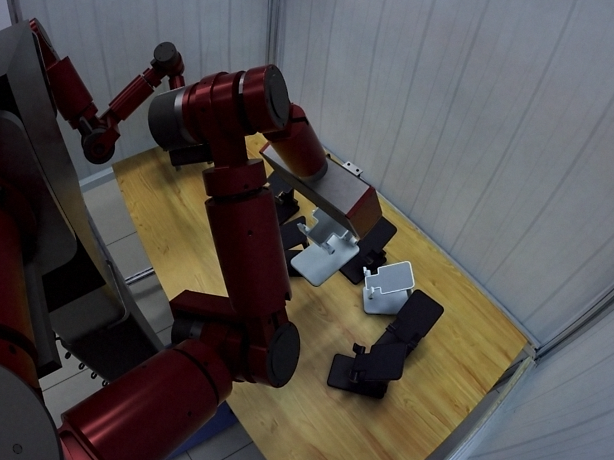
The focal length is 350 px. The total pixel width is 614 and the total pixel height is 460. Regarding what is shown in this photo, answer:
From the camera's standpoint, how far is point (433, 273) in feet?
2.60

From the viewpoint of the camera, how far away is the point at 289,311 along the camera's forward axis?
2.290 feet

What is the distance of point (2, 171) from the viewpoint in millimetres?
217

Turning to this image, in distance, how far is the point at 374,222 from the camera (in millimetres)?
429

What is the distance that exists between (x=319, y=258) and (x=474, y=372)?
1.364 ft

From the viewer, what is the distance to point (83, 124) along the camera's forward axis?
64.2 centimetres

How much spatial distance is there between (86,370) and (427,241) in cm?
141.7

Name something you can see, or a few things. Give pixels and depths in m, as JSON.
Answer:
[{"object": "black phone stand", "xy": [374, 375], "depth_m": 0.522}]

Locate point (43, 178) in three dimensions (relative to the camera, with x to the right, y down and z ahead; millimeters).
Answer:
(-238, -47, 250)

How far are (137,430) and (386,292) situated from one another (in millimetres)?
514

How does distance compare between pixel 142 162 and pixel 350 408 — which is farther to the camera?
pixel 142 162

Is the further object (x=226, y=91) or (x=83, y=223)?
(x=83, y=223)

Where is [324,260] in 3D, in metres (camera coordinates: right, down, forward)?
(0.030, 0.051, 0.578)

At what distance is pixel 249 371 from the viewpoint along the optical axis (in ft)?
1.17

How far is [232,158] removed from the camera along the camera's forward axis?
292 millimetres

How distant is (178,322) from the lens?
0.40 metres

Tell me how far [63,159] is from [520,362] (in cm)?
108.1

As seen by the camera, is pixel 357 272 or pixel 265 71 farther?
pixel 357 272
